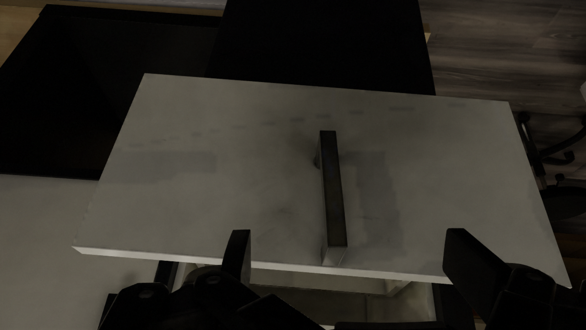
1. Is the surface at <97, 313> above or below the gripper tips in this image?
Below.
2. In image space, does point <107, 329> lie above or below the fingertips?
Below.
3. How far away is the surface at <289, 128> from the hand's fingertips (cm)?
14 cm.
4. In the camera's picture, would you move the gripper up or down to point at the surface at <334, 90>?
Up.
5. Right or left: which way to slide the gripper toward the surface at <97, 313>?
Left.
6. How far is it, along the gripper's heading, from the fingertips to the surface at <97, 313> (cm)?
21 cm.
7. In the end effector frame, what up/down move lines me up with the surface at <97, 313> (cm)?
Down by 19 cm.
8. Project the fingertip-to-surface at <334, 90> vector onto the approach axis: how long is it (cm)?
17 cm.
